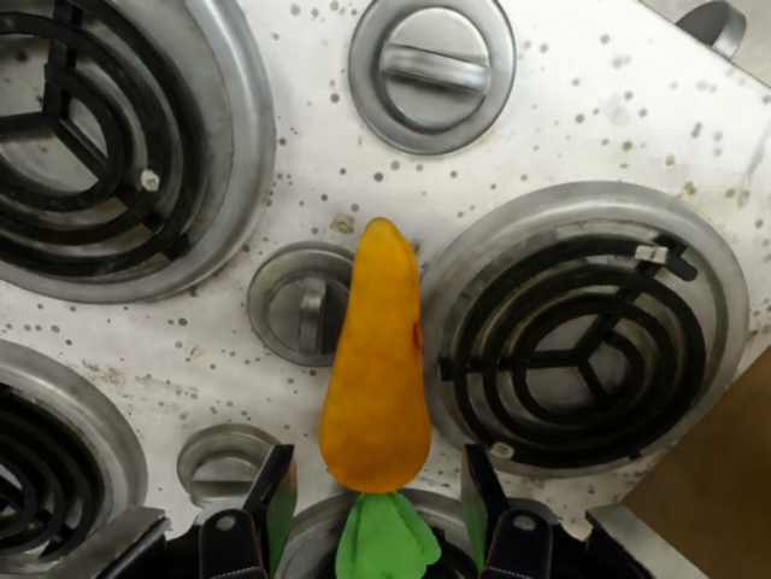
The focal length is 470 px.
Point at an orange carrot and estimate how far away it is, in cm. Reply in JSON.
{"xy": [374, 367], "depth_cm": 15.7}
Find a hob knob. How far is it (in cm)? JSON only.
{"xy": [446, 88], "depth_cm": 14.4}
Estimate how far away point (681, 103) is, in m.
0.157
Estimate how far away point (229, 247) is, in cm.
16.6
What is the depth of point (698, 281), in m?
0.177
